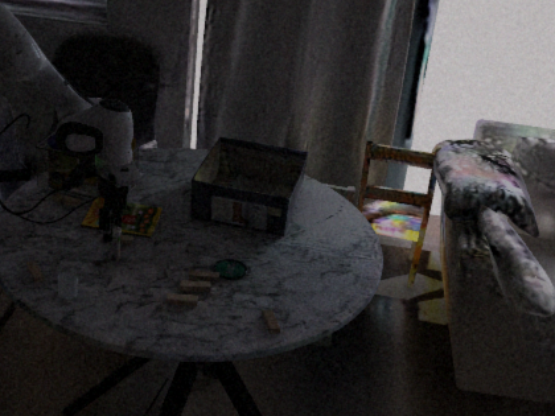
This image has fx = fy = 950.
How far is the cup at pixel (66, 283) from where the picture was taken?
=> ~2.20 m
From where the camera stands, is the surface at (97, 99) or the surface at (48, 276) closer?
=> the surface at (48, 276)
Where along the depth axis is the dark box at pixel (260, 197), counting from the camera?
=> ~2.54 m
